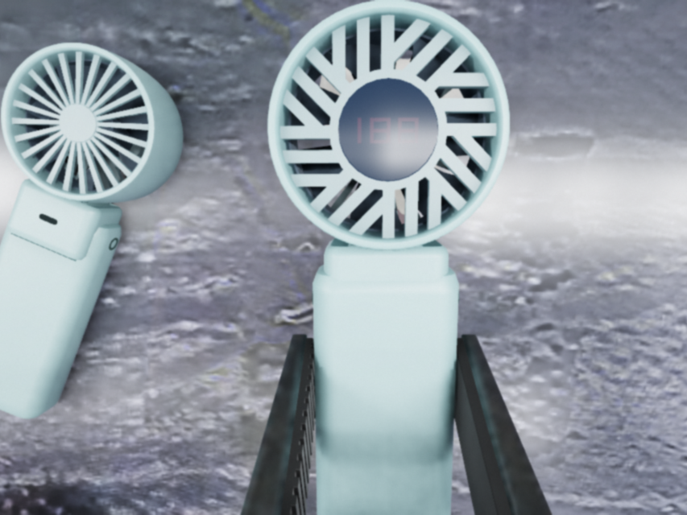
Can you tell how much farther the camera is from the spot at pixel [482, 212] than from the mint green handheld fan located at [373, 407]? The spot at pixel [482, 212] sits 89 mm further back.
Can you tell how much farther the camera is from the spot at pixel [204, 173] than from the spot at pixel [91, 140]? The spot at pixel [204, 173] sits 30 mm further back.
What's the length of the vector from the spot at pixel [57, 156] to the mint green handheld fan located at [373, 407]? Looks like 179 mm.
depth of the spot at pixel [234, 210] The camera is 228 mm from the spot at pixel [234, 210].
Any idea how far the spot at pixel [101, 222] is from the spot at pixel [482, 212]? roughly 182 mm
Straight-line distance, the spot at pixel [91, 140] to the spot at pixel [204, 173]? approx 50 mm
